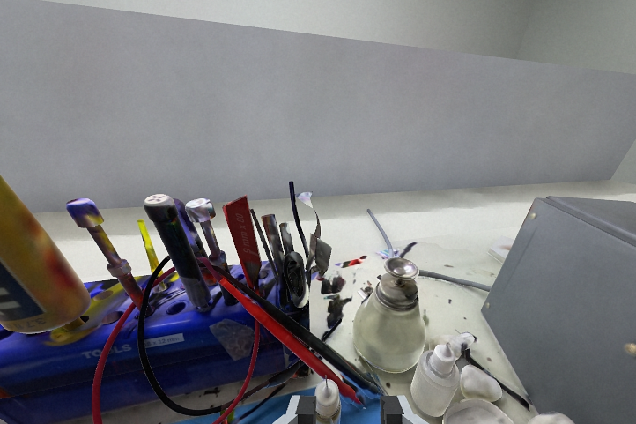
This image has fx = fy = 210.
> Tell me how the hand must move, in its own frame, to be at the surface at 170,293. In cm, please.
15.9 cm to the left; 5.5 cm up; 5.9 cm forward.
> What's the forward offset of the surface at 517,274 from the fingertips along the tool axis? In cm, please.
9.9 cm.
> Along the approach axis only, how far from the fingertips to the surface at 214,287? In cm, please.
6.6 cm.
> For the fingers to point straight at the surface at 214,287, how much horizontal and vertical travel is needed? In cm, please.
12.3 cm to the left; 5.8 cm up.
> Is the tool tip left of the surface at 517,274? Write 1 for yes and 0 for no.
1
